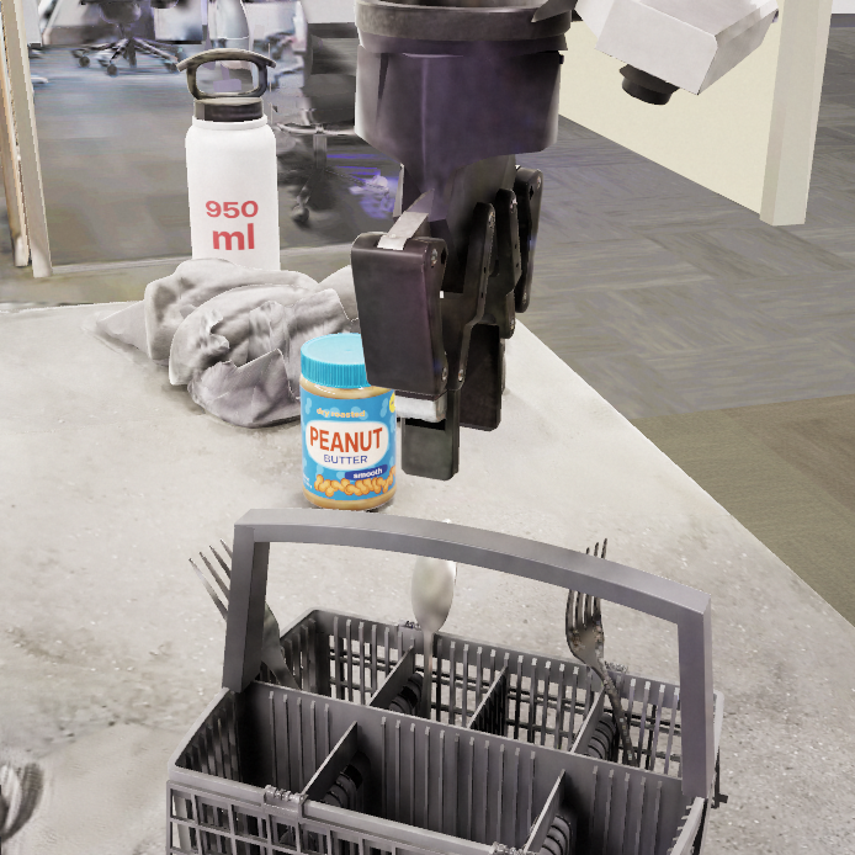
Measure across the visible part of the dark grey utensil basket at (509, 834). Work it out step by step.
Real size ≈ 23.6 cm
Edge pixels: (191, 726), (721, 726)
Size in pixels = 721 − 191 = 530 px
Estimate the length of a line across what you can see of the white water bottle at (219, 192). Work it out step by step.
Real size ≈ 9.0 cm
Edge pixels: (188, 194), (277, 191)
Size in pixels = √((277 − 188)² + (194 − 191)²) = 89 px
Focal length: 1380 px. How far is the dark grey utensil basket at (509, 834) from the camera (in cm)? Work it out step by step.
Depth = focal length × real size / size in pixels = 1380 × 23.6 / 530 = 61.4 cm
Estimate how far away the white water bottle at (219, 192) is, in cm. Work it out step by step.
Depth = focal length × real size / size in pixels = 1380 × 9.0 / 89 = 139.6 cm
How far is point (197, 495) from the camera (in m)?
1.099
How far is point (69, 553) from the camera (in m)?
1.007
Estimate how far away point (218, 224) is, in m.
1.404
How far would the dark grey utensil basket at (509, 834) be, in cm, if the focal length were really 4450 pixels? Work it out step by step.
Depth = focal length × real size / size in pixels = 4450 × 23.6 / 530 = 198.2 cm
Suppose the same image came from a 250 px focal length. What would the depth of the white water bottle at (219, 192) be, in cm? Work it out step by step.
Depth = focal length × real size / size in pixels = 250 × 9.0 / 89 = 25.3 cm
